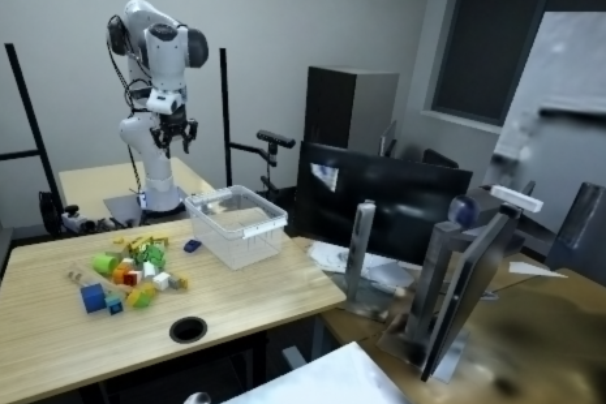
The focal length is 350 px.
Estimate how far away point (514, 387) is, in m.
0.986
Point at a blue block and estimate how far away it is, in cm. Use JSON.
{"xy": [97, 300], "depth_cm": 93.6}
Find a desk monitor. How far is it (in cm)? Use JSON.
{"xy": [330, 203], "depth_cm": 119.7}
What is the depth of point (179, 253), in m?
1.210
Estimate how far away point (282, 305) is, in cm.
99.4
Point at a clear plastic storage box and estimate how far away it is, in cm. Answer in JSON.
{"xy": [231, 220], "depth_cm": 139.0}
